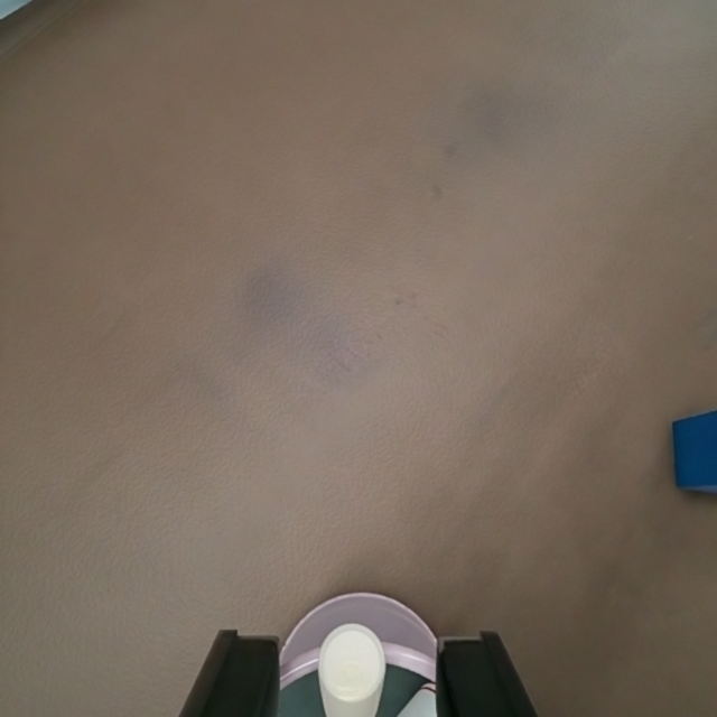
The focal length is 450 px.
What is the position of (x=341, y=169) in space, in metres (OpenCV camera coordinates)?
(-0.011, -0.122, 0.291)

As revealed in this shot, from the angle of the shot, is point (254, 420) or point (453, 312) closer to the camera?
point (254, 420)

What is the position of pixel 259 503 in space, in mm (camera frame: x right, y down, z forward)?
(-50, 73, 227)

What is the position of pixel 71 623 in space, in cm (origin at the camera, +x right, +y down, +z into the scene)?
(-13.4, 12.3, 20.9)

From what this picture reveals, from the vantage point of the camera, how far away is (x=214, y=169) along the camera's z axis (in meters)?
0.290

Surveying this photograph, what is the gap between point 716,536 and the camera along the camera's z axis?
0.224 metres

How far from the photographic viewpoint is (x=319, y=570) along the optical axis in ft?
0.713

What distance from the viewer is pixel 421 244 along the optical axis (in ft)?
0.900

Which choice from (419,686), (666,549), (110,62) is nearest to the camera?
(419,686)

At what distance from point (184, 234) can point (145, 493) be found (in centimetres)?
15.2

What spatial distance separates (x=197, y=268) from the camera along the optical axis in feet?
0.877

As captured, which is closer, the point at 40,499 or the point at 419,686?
the point at 419,686

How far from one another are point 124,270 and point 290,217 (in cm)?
10.4

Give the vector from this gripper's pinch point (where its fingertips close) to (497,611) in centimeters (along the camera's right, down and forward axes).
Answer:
(6.6, 4.2, 9.8)

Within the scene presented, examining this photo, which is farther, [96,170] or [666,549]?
[96,170]

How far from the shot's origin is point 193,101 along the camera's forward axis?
1.007 feet

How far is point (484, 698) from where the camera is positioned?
91 millimetres

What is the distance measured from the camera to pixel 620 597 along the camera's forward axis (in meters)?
0.215

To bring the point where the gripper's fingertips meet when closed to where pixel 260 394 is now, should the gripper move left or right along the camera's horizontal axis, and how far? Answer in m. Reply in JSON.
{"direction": "left", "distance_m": 0.053}

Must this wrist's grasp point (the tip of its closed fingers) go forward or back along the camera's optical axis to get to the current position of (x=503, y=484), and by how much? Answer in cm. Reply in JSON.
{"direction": "forward", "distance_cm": 11.6}

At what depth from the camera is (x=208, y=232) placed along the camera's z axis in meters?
0.275

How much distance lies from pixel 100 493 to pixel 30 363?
8.5 cm

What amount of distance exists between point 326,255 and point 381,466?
5.04 inches

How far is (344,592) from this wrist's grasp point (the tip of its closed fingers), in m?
0.105

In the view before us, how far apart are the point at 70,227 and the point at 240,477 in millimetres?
188

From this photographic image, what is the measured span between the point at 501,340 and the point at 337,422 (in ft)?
0.341

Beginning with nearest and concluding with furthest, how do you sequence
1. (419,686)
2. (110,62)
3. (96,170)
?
(419,686), (96,170), (110,62)
